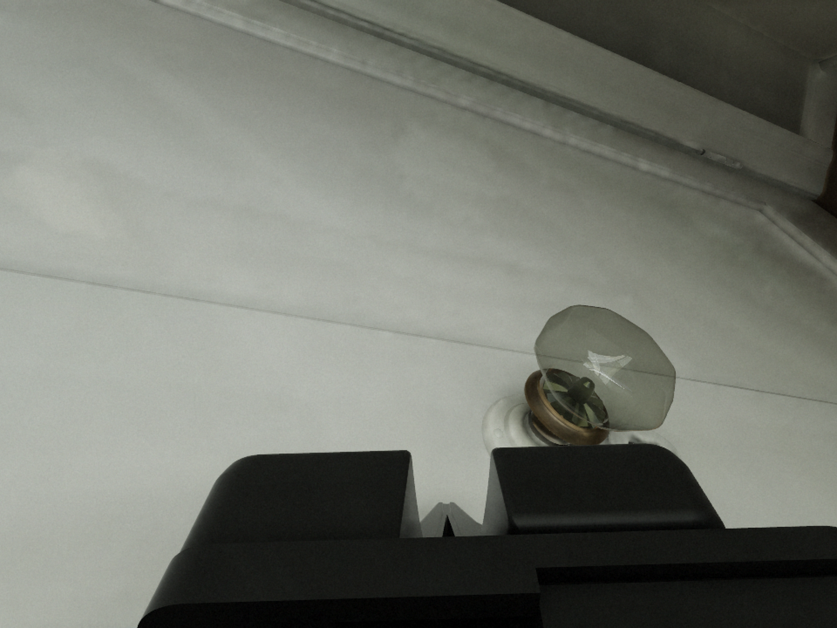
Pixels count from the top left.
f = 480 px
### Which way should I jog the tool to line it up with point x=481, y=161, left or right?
right

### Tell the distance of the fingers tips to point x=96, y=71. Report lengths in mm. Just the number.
398

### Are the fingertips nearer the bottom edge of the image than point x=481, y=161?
yes

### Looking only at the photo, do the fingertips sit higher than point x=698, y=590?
yes

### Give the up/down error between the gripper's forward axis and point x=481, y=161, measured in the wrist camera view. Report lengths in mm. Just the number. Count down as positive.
-32

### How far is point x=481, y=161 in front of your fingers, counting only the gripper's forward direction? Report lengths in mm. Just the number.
409

